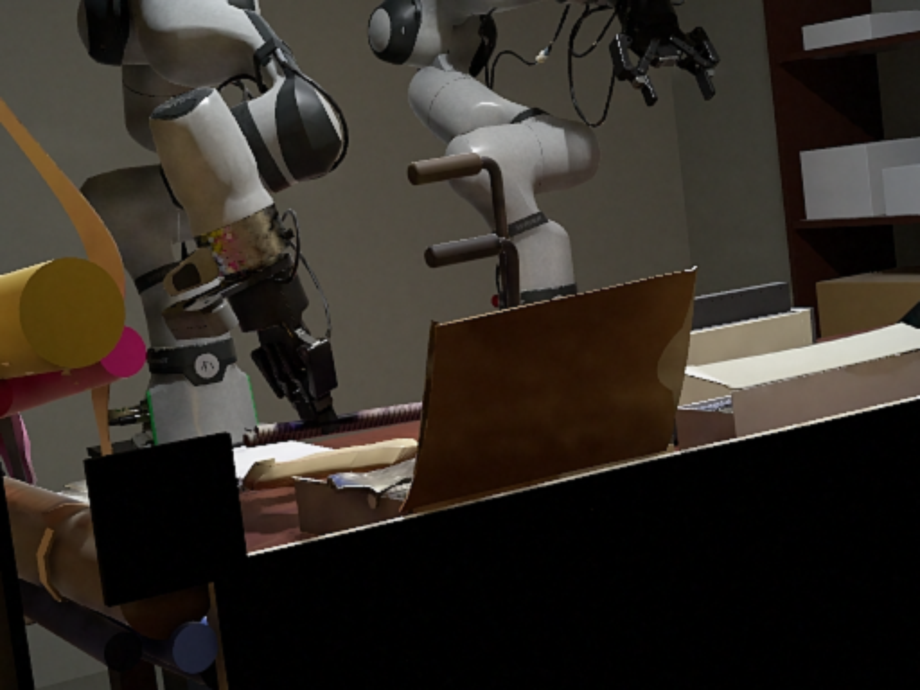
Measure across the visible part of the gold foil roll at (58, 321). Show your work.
Actual size ≈ 8.3 cm
Endpoints: (50, 260), (66, 370)
Size in pixels = sqrt((66 - 50)^2 + (370 - 260)^2) = 111 px
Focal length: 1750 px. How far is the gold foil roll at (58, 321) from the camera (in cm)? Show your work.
Depth = focal length * actual size / size in pixels = 1750 * 8.3 / 111 = 130.9 cm
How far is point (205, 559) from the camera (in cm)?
134.4
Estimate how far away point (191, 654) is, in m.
1.346
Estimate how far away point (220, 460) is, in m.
1.348
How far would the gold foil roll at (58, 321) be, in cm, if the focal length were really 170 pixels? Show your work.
Depth = focal length * actual size / size in pixels = 170 * 8.3 / 111 = 12.7 cm
